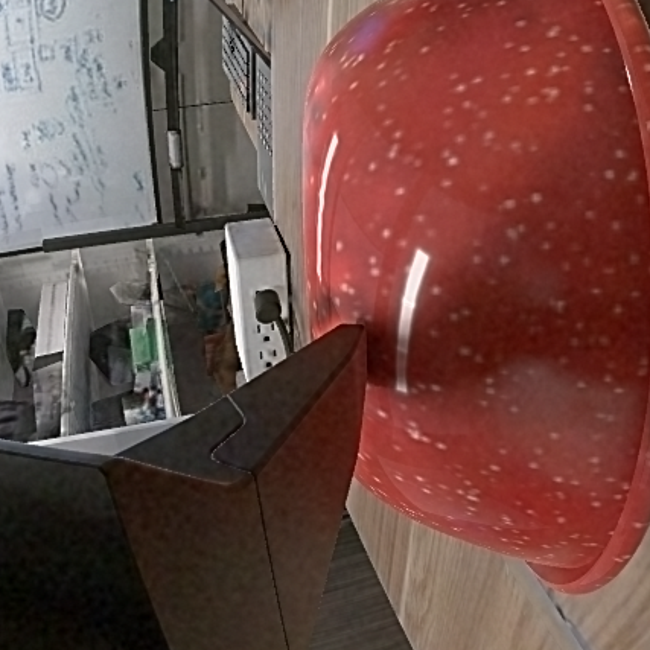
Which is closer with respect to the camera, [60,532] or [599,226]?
[60,532]

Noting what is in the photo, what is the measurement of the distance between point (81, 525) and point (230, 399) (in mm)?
38

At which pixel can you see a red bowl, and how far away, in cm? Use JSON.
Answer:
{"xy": [510, 344], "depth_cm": 9.5}

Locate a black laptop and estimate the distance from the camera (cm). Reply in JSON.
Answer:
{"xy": [264, 116], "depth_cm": 86.5}

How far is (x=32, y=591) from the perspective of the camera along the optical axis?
0.04m

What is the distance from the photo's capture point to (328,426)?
0.274 ft

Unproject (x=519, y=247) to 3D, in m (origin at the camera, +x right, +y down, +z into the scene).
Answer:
(0.028, -0.011, 0.092)

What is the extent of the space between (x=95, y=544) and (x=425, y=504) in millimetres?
93

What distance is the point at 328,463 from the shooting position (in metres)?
0.09

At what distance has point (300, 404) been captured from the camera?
0.08m

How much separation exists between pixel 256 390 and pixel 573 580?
8.6cm

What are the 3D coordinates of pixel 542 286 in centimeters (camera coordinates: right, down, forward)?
(3.1, -0.5, 9.1)

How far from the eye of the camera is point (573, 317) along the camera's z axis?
0.09 metres

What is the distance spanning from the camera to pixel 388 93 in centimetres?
10.5

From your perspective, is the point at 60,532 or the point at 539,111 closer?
the point at 60,532

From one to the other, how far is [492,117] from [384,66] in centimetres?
2.4

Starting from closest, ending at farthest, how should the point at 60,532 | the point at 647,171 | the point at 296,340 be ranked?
the point at 60,532 < the point at 647,171 < the point at 296,340

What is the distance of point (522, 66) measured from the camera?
94 mm

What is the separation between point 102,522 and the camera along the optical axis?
4.0 centimetres
